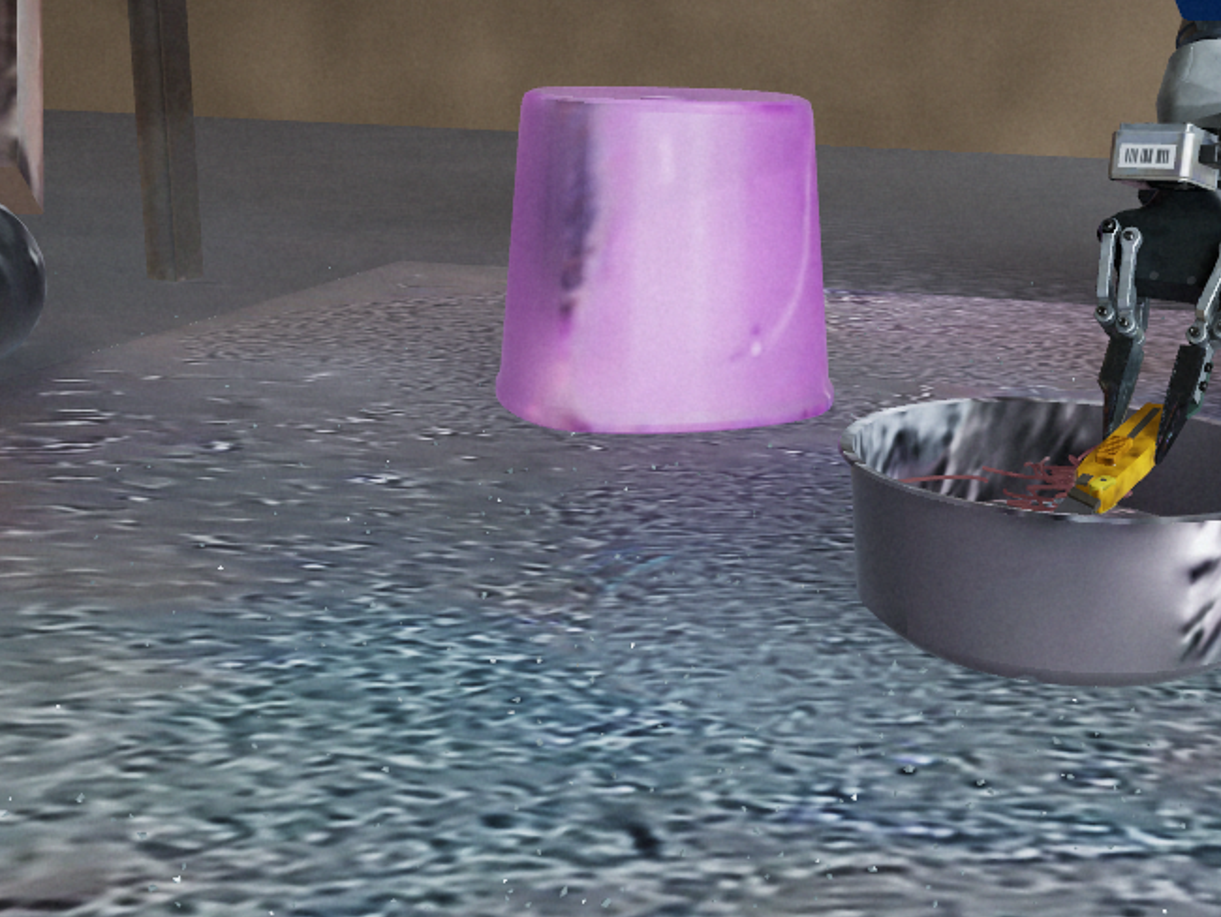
Q: teleop here, will the purple tapered cylinder at pixel (x=709, y=265) fit between the pads at 40 centimetres open? (yes/no)
A: Yes
Q: At what distance from the camera does the yellow utility knife at pixel (x=1129, y=465) appear?
A: 77.6 centimetres
